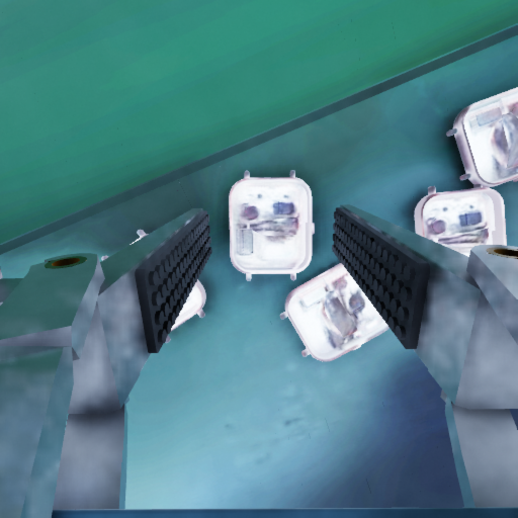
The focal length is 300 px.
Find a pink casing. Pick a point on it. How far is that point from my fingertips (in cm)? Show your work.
Where the fingertips would meet: pixel (271, 230), depth ≈ 13.4 cm
Pink casing: pixel (263, 213), depth ≈ 14.6 cm
Ahead = object depth − fingertip depth = 14.6 − 13.4 = 1.2 cm
Right of the fingertips ≈ -0.3 cm
Down from the fingertips ≈ -0.9 cm
Distance = √(ahead² + right² + down²) = √(1.2² + (-0.3)² + (-0.9)²) = 1.5 cm
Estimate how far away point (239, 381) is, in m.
0.157
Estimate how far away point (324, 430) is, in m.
0.159
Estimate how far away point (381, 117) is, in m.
0.147
